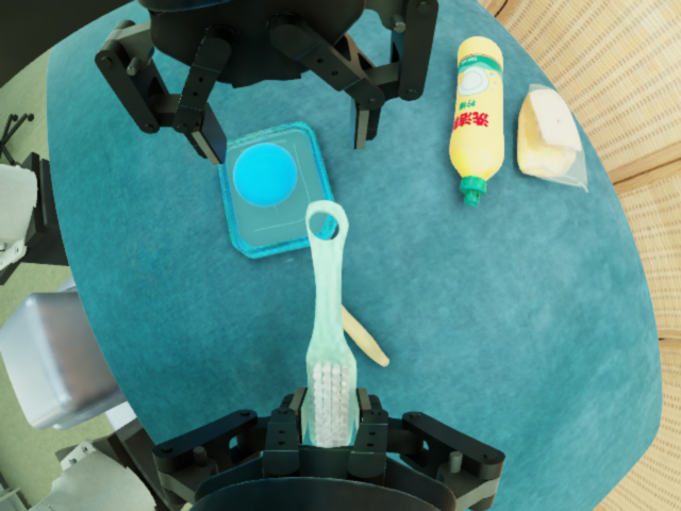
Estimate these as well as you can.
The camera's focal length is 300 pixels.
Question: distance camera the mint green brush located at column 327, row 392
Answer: 15.6 centimetres

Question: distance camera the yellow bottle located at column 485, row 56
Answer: 26.1 centimetres

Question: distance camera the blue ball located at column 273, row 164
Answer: 24.2 centimetres

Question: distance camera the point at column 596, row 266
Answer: 30.0 centimetres

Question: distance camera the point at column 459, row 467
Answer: 8.4 centimetres

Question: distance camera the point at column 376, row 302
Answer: 29.7 centimetres

